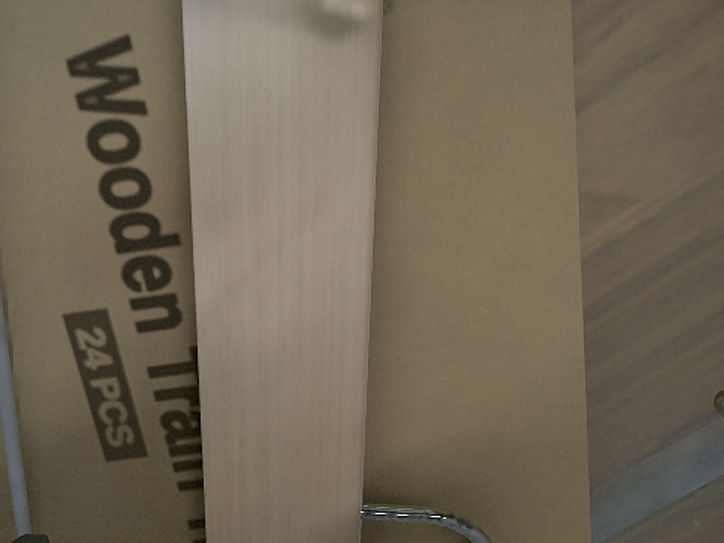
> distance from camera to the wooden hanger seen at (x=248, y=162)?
Approximately 13.4 centimetres.
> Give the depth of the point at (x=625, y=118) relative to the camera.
Depth: 21.2 centimetres.
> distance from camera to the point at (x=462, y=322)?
16.0 centimetres from the camera.
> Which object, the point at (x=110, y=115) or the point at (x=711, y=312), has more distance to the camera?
The point at (x=711, y=312) is farther.
